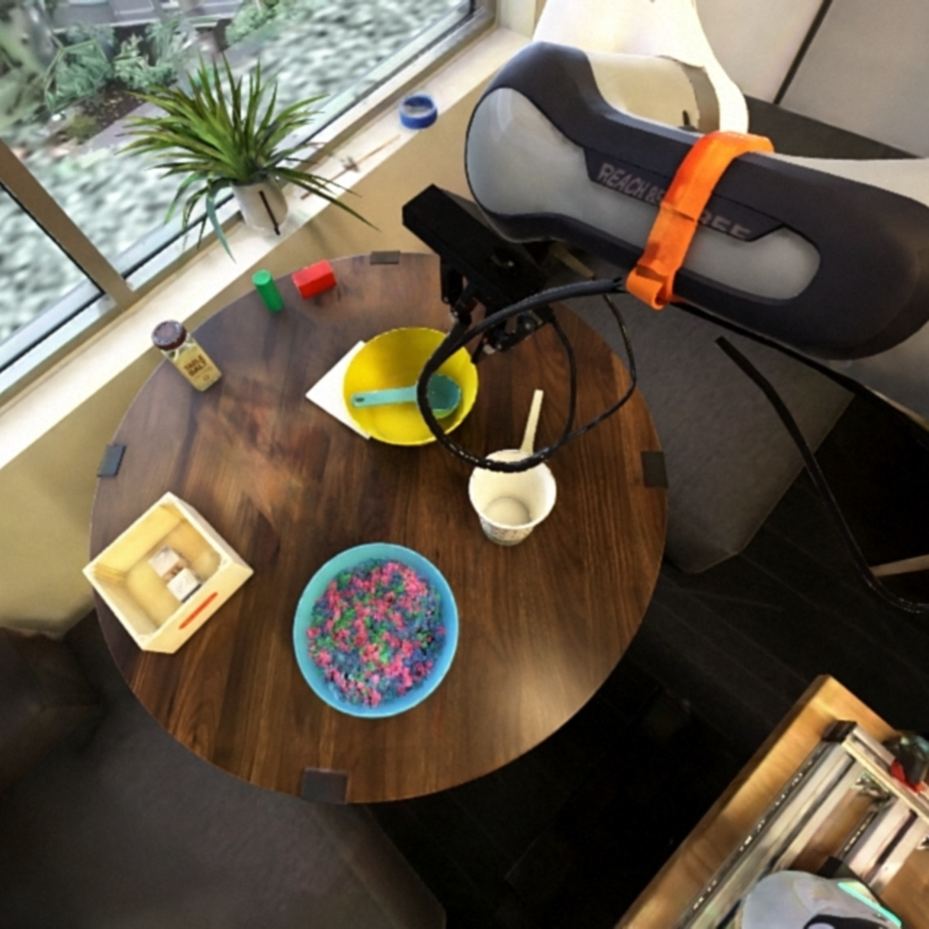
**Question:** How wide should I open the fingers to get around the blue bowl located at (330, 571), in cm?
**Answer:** around 17.6 cm

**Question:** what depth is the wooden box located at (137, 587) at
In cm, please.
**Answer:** around 64.1 cm

